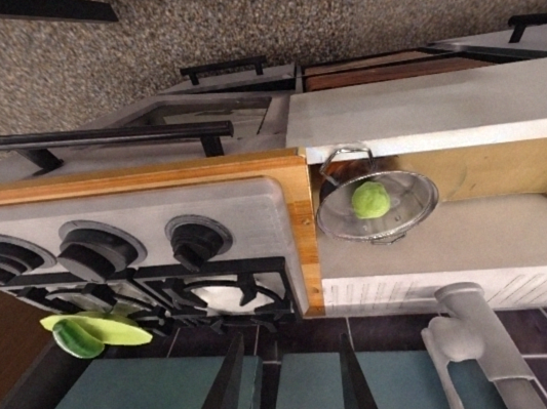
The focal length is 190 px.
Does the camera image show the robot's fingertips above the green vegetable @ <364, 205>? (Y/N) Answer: N.
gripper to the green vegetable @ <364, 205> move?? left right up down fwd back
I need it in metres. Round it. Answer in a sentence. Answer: The gripper-frame move from the fingertips to the green vegetable @ <364, 205> is 0.06 meters to the right, 0.04 meters up and 0.07 meters forward.
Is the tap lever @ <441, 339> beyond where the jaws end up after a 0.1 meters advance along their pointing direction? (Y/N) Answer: N
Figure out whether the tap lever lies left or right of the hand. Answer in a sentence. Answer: Relative to the end effector, the tap lever falls on the right.
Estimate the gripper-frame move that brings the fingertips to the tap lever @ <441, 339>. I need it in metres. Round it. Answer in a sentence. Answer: Go 0.15 meters to the right, 0.10 meters down and 0.07 meters forward.
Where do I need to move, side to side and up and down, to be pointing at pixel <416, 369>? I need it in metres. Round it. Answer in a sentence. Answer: The end effector points straight at pixel <416, 369> after shifting 0.13 meters to the right and 0.15 meters down.
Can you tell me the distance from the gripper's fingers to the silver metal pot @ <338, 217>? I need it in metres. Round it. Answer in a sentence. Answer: From the end effector fingertips to the silver metal pot it is 0.13 meters.
